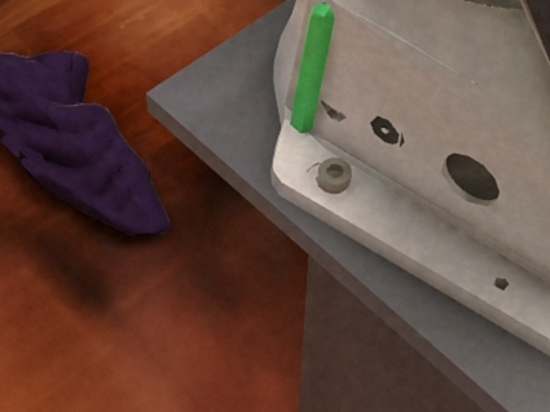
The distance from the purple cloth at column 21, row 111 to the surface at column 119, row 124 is 3 inches.
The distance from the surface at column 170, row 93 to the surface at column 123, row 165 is 20 inches.
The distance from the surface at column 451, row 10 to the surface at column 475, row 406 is 9 inches.
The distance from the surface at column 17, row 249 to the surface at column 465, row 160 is 23 inches.
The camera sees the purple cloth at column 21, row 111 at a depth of 42 inches.
